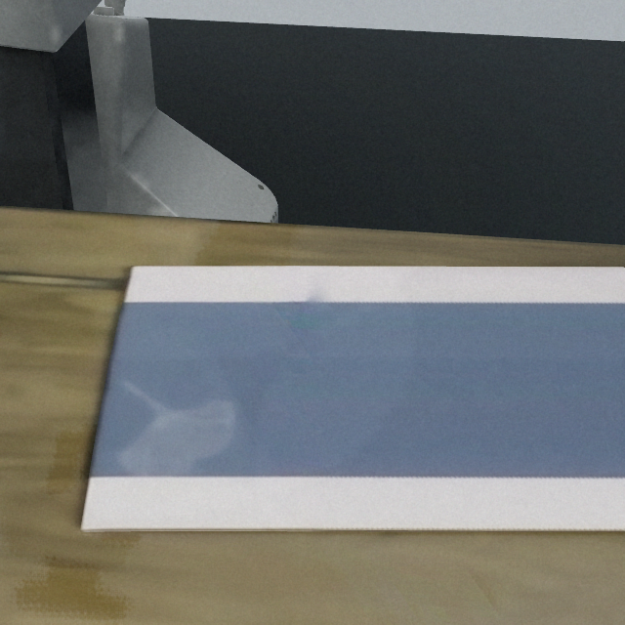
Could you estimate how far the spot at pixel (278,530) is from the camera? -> About 86.4 cm from the camera.
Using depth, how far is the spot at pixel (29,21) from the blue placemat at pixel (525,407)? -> 78.6 cm or so.
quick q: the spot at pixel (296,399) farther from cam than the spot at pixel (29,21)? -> no
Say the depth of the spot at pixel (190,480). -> 89.9 cm from the camera.
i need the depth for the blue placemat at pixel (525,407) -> Around 95.9 cm.
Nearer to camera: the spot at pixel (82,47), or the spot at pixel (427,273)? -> I'd say the spot at pixel (427,273).
